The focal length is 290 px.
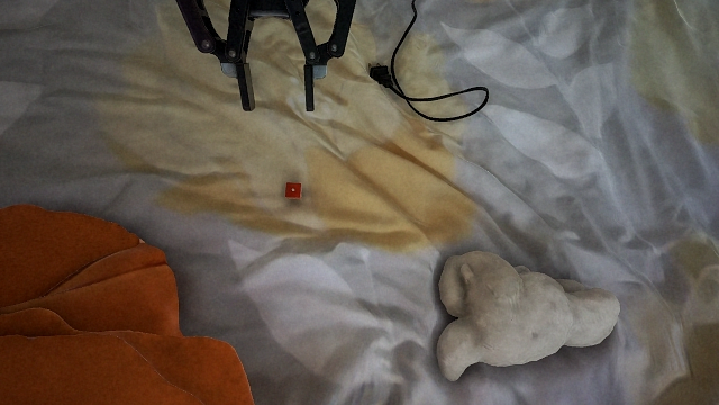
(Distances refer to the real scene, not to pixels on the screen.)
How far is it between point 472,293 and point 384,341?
0.096 m

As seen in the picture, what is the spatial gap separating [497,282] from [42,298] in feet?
1.056

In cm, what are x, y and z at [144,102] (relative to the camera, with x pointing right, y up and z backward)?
(-22.8, 10.5, -30.6)

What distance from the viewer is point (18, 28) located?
302 mm

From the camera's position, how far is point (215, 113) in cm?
32.4

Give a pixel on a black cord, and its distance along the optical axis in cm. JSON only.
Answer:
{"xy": [374, 71], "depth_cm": 38.4}

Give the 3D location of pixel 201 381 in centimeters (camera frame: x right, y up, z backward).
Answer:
(-7.2, -8.2, -13.2)

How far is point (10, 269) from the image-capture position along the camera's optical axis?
0.599ft

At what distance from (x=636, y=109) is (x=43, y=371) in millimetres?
738

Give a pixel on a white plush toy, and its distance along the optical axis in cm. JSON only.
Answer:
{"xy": [549, 312], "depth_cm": 25.8}

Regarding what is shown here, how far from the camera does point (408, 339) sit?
0.933 feet

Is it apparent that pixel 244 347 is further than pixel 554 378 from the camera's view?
No

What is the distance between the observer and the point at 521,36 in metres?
0.482

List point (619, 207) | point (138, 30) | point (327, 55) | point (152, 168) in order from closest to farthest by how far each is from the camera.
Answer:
point (327, 55) < point (152, 168) < point (138, 30) < point (619, 207)

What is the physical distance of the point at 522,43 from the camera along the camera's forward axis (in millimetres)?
476

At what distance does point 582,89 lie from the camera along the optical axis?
480 millimetres

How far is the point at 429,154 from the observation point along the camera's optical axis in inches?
13.74

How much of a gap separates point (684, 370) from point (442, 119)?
1.322 ft

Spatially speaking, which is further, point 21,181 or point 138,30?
point 138,30
